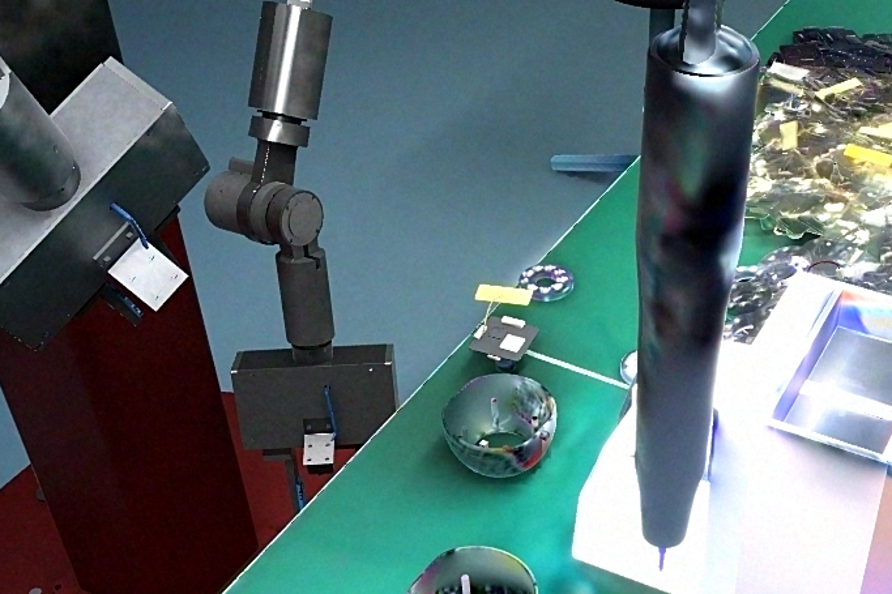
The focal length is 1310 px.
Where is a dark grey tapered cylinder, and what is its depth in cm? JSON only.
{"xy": [707, 92], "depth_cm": 50.4}
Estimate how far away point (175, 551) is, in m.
1.259
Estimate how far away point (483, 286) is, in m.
0.941
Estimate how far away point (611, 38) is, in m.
2.991
